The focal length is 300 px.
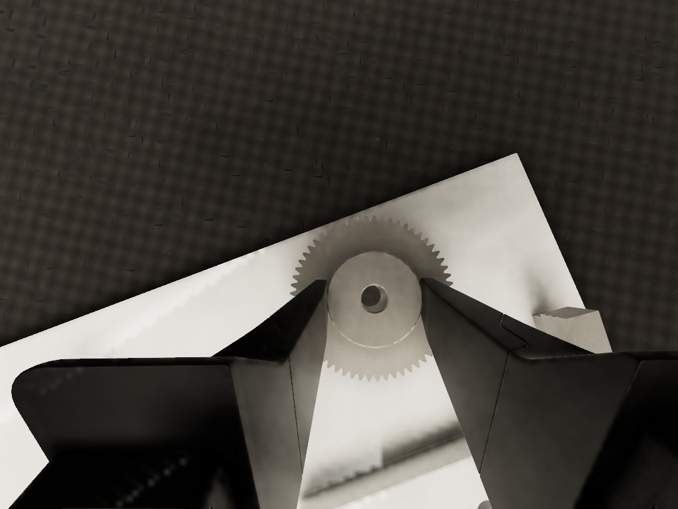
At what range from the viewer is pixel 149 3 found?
0.16 meters

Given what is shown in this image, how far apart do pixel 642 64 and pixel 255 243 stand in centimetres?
21.7

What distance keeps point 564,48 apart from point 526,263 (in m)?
0.12

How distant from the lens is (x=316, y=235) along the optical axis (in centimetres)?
14.4

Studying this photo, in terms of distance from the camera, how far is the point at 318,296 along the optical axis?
9.1 centimetres

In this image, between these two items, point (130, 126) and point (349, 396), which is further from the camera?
point (130, 126)

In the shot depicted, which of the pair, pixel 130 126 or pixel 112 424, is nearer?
pixel 112 424

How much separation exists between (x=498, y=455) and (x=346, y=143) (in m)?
0.14

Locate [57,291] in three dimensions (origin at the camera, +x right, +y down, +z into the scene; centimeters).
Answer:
(-14.2, 1.9, 15.3)

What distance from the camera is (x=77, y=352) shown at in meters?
0.14

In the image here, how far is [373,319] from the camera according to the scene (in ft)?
0.34

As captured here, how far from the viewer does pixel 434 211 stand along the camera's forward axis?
0.472 ft

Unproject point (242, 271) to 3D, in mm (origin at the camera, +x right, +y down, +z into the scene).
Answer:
(-46, 8, 144)

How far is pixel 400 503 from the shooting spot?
0.398ft

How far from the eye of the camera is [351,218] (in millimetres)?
144

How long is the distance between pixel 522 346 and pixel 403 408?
0.305 ft

